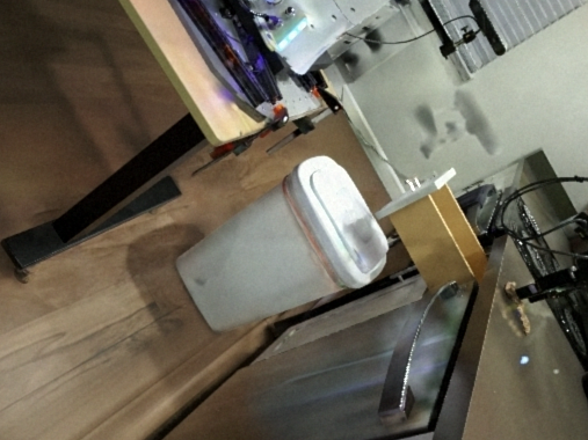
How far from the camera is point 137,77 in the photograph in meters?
1.924

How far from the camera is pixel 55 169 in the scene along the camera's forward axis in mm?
1406

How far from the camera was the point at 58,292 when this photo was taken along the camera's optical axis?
1.237 m

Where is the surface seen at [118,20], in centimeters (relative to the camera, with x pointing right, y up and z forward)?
(-71.1, 80.6, 199.7)

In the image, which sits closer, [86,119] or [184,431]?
[184,431]

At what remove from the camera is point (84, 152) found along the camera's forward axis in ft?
5.006

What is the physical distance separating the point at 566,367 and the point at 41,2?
1.936 m

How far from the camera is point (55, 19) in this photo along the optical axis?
169.8 centimetres

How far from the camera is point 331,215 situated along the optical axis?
1.326 m

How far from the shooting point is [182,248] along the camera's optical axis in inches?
66.37

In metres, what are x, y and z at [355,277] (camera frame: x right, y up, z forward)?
(0.163, -0.156, 1.325)

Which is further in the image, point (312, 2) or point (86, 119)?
point (86, 119)

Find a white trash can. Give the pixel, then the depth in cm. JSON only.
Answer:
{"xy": [238, 278], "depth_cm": 150.0}

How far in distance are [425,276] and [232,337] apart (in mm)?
746

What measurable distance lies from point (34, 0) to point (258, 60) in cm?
114.9

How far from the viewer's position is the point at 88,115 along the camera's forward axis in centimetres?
161.6

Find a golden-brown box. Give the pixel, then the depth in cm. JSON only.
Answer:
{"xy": [435, 241], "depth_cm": 121.5}

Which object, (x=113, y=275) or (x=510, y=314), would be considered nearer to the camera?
(x=510, y=314)

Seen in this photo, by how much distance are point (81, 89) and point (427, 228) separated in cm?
121.3
